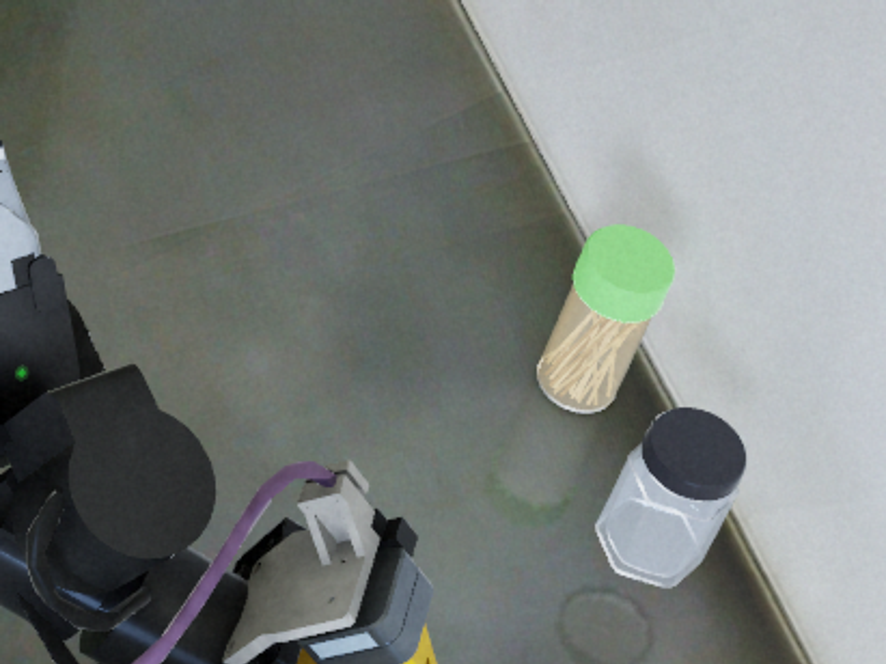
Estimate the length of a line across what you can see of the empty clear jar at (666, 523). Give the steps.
True span ≈ 5.4 cm
Edges: (610, 497), (711, 544)
Span in pixels = √((711 − 610)² + (544 − 497)²) = 111 px
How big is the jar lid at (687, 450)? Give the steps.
True span ≈ 4.9 cm
Edges: (647, 430), (741, 477)
Span in pixels = √((741 − 647)² + (477 − 430)²) = 105 px
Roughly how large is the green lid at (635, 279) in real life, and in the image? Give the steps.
True span ≈ 4.5 cm
Edges: (581, 254), (666, 293)
Span in pixels = √((666 − 581)² + (293 − 254)²) = 94 px
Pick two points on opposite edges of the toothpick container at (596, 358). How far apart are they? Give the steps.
True span ≈ 4.2 cm
Edges: (549, 338), (627, 372)
Span in pixels = √((627 − 549)² + (372 − 338)²) = 85 px
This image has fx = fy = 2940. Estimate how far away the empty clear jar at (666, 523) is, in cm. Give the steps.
Depth = focal length × true span ÷ span in pixels = 2940 × 5.4 ÷ 111 = 143.0 cm
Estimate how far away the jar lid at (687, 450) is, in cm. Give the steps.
Depth = focal length × true span ÷ span in pixels = 2940 × 4.9 ÷ 105 = 137.2 cm
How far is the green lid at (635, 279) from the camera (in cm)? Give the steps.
Depth = focal length × true span ÷ span in pixels = 2940 × 4.5 ÷ 94 = 140.7 cm
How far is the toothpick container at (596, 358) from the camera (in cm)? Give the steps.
Depth = focal length × true span ÷ span in pixels = 2940 × 4.2 ÷ 85 = 145.3 cm
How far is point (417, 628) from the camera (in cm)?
110.1
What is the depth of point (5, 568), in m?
1.103
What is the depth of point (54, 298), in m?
1.115
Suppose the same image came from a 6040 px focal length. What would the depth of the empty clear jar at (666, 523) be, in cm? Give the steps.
Depth = focal length × true span ÷ span in pixels = 6040 × 5.4 ÷ 111 = 293.8 cm
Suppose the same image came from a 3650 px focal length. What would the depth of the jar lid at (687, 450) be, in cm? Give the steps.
Depth = focal length × true span ÷ span in pixels = 3650 × 4.9 ÷ 105 = 170.3 cm
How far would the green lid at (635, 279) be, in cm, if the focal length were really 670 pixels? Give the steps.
Depth = focal length × true span ÷ span in pixels = 670 × 4.5 ÷ 94 = 32.1 cm
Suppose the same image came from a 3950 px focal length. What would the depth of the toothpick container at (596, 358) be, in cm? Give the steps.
Depth = focal length × true span ÷ span in pixels = 3950 × 4.2 ÷ 85 = 195.2 cm
